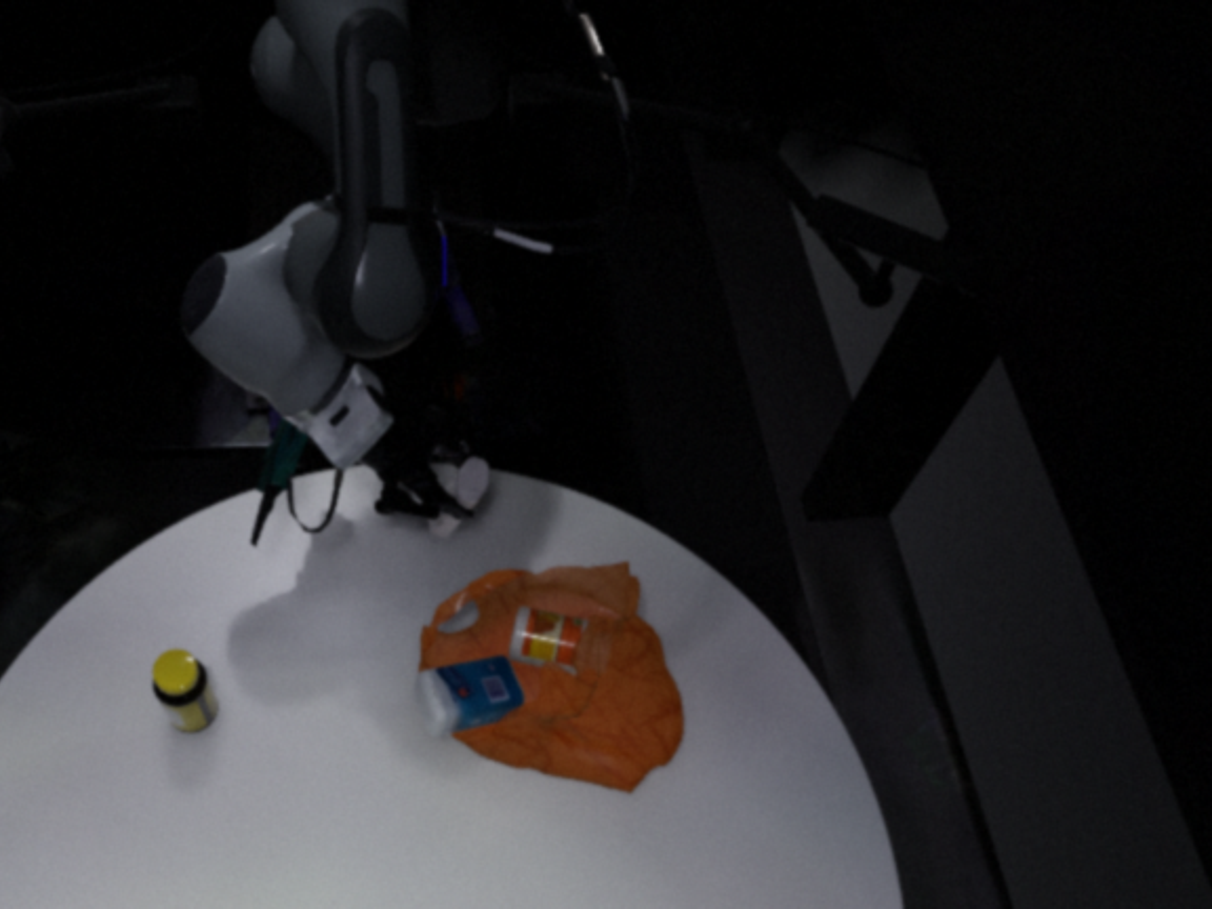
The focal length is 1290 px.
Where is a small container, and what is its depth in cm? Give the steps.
Pixel: (442, 708)
Edge pixels: (417, 706), (519, 682)
Size in pixels = sqrt((519 - 417)^2 + (706 - 682)^2) = 105 px
True size: about 10.0 cm
Distance = focal length * true size / size in pixels = 1290 * 10.0 / 105 = 122.9 cm
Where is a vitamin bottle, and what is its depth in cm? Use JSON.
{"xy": [188, 708], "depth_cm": 118.6}
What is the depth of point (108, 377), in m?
1.545
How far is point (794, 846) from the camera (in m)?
1.198
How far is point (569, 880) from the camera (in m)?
1.179
